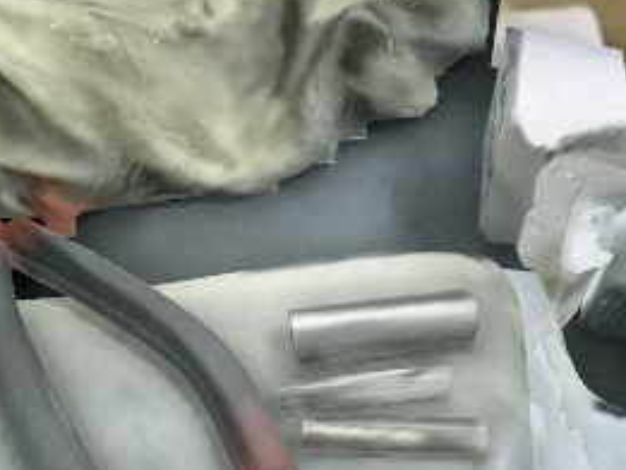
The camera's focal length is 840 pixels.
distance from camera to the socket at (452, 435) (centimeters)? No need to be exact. about 20 cm
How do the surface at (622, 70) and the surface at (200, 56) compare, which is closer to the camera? the surface at (622, 70)
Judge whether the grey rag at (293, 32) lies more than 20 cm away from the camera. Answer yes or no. yes
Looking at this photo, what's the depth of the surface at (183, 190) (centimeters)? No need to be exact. about 26 cm
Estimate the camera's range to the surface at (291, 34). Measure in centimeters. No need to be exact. about 27 cm
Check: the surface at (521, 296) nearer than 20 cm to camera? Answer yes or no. no
